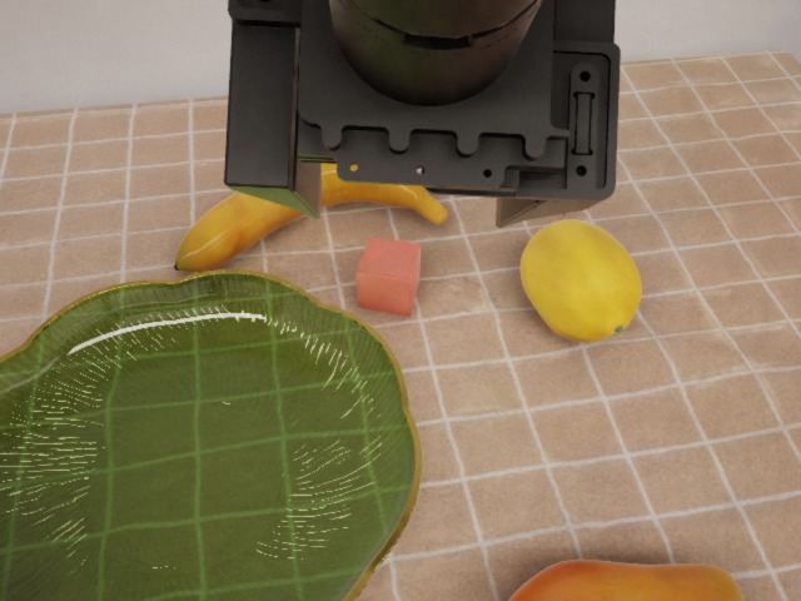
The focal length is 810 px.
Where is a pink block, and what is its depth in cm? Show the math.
Pixel: (383, 269)
Edges: (381, 311), (393, 240)
Size in pixels = √((393 - 381)² + (311 - 240)²) = 72 px
Real size ≈ 4.7 cm
Depth = focal length × real size / size in pixels = 810 × 4.7 / 72 = 52.9 cm
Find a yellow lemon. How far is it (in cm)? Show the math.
Pixel: (593, 287)
Edges: (545, 226), (616, 332)
Size in pixels = √((616 - 545)² + (332 - 226)²) = 128 px
Real size ≈ 7.9 cm
Depth = focal length × real size / size in pixels = 810 × 7.9 / 128 = 50.0 cm
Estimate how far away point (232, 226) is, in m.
0.54
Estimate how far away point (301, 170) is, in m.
0.28
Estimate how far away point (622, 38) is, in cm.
74.4
